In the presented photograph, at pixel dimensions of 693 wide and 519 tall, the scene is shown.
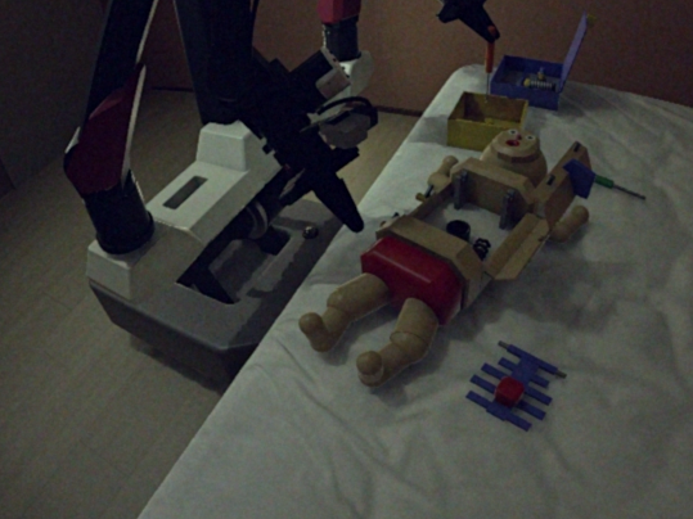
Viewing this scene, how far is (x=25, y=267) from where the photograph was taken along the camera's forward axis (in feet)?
5.230

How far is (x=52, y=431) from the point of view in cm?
108.7

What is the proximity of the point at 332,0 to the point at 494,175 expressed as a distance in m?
0.580

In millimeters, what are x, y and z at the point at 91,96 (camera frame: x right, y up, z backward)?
(-290, 178, -466)

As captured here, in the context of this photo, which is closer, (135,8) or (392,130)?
(135,8)

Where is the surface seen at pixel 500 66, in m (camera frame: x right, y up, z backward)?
(0.355, 0.441, -0.995)

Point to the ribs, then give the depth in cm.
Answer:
(525, 368), 48.0 cm

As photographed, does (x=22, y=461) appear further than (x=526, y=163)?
Yes

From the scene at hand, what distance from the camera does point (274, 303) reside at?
1030 millimetres

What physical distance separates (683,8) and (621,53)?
0.320 m

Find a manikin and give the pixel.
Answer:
(423, 280)

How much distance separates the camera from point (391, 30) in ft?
6.232

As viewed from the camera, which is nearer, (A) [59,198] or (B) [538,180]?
(B) [538,180]

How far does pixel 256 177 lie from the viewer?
2.654 ft

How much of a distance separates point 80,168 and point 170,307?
0.581 metres

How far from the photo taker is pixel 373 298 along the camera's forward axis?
535mm

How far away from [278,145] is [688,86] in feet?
5.820

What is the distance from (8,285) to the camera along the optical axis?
1.525 m

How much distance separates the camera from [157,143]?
2.200 meters
